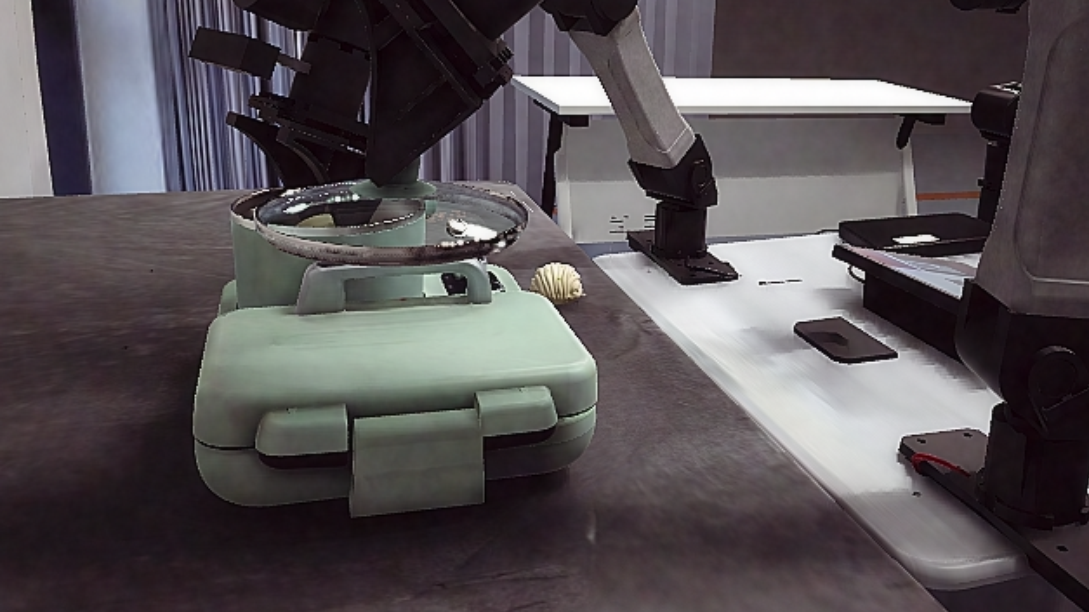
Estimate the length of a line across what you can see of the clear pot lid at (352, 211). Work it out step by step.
Real span ≈ 15.7 cm
Endpoints: (255, 211), (528, 211)
Span in the image = 528 − 255 = 273 px
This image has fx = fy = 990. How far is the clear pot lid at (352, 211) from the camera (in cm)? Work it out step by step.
Distance from the camera = focal length × real span / span in the image = 990 × 15.7 / 273 = 56.9 cm
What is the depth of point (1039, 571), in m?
0.595
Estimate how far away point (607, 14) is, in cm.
96.4
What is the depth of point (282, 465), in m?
0.577
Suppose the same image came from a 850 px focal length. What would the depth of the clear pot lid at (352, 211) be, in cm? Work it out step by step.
Distance from the camera = focal length × real span / span in the image = 850 × 15.7 / 273 = 48.9 cm
